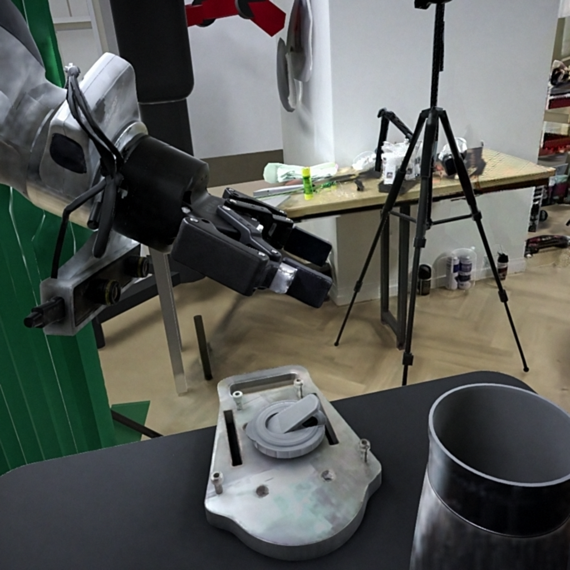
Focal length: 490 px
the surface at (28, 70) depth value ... 29.8 cm.
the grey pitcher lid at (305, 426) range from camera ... 58.1 cm.
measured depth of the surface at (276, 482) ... 51.6 cm.
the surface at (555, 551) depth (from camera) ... 26.2 cm.
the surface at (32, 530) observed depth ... 50.9 cm.
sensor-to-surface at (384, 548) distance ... 46.4 cm.
